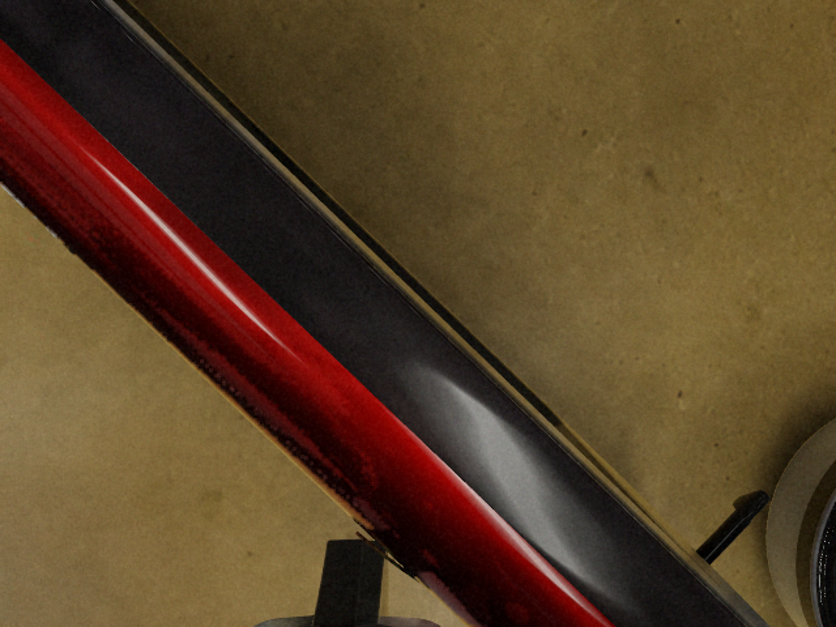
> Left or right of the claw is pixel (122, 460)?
Left.
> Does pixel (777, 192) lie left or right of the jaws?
Right.
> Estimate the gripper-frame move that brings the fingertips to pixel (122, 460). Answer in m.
0.114 meters to the left, 0.055 meters down, 0.223 meters forward.
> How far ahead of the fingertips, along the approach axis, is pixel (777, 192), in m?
About 0.247 meters.
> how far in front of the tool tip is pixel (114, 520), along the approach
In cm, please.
About 21.9 centimeters.
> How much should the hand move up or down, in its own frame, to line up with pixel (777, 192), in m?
0.057 meters up.
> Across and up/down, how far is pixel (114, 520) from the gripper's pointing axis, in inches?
4.7 inches to the left, 3.2 inches down.
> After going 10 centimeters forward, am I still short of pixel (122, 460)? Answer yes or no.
Yes.
